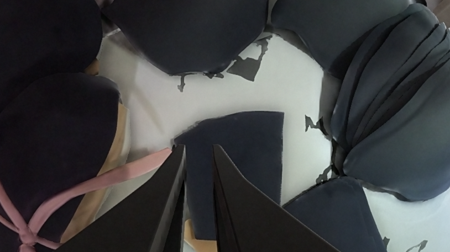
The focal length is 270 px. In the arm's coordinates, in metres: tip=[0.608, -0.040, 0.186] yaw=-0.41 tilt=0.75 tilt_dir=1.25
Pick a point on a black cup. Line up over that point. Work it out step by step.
Black cup: at (343, 20)
Going straight down, the gripper lands at: (211, 157)
Error right in the image ≈ 0.112 m
Error up in the image ≈ 0.103 m
Image right, in the arm's axes = (cos(yaw), sin(yaw)) = (cos(-0.41), sin(-0.41)) = (0.917, -0.399)
Image up, in the arm's axes = (-sin(yaw), cos(yaw)) = (0.399, 0.917)
Move = error right × image right + error up × image up = 0.112 × (0.917, -0.399) + 0.103 × (0.399, 0.917) = (0.144, 0.050) m
New position = tip + move = (0.608, -0.040) + (0.144, 0.050) = (0.752, 0.010) m
Distance to move = √(0.144² + 0.050²) = 0.152 m
Lined up already (within 0.02 m)? 0.152 ≥ 0.02, so no
